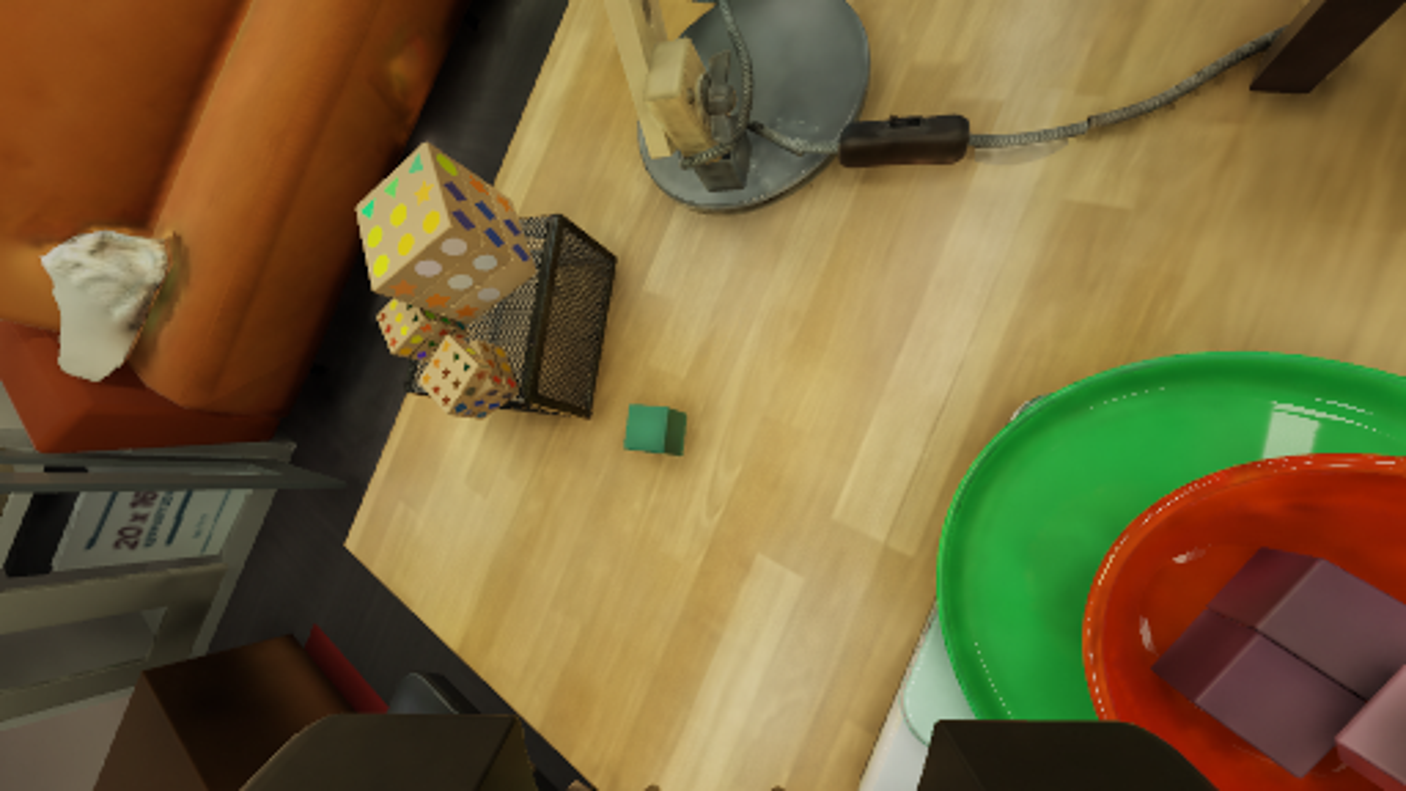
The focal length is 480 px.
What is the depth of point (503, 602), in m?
0.31
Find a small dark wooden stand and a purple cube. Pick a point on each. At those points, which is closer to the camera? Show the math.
Small dark wooden stand: pixel (1346, 26), depth ≈ 16.6 cm
Purple cube: pixel (1289, 715), depth ≈ 12.6 cm
Depths: 12.6 < 16.6
Answer: purple cube
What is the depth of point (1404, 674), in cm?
11.5
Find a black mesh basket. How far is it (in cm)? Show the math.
Location: (556, 322)
Opposite edges: (522, 411), (555, 214)
Apparent size = √((555 − 522)² + (411 − 214)²) = 200 px
Real size ≈ 11.2 cm
Distance from the camera = focal length × real size / apparent size = 480 × 11.2 / 200 = 26.9 cm
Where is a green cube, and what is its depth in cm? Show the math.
Location: (646, 421)
Opposite edges: (626, 426), (686, 433)
Apparent size = √((686 − 626)² + (433 − 426)²) = 60 px
Real size ≈ 3.5 cm
Distance from the camera = focal length × real size / apparent size = 480 × 3.5 / 60 = 28.0 cm
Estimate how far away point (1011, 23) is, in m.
0.24
